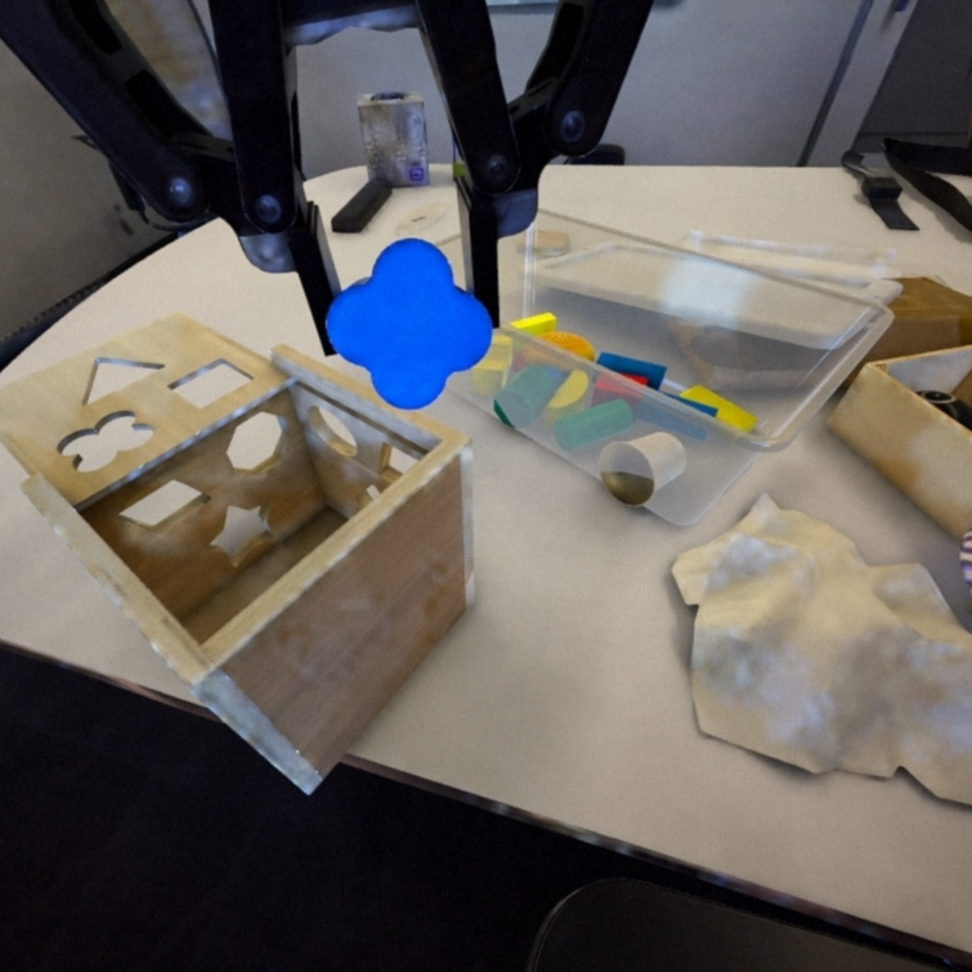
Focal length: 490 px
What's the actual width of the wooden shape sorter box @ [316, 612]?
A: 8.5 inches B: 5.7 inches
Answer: B
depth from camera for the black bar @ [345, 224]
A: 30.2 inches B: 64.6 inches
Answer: A
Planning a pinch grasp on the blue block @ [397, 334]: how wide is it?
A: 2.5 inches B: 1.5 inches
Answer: B
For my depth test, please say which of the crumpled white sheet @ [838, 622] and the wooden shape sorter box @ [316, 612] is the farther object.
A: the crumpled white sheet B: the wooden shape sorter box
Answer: A
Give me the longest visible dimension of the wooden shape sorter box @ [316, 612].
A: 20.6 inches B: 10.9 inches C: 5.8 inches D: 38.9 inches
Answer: B
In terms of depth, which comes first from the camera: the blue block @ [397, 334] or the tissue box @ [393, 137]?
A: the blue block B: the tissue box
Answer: A
